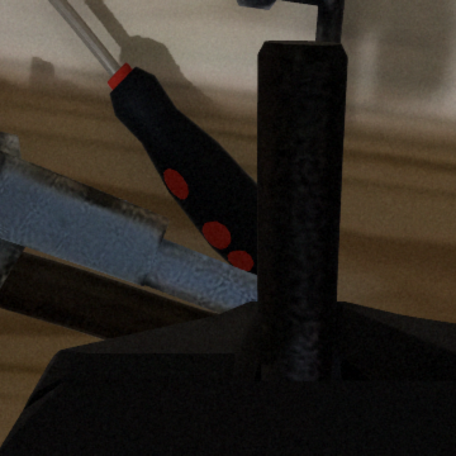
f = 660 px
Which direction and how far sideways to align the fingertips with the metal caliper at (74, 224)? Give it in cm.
left by 7.1 centimeters
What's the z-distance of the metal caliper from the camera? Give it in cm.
22.7 centimeters
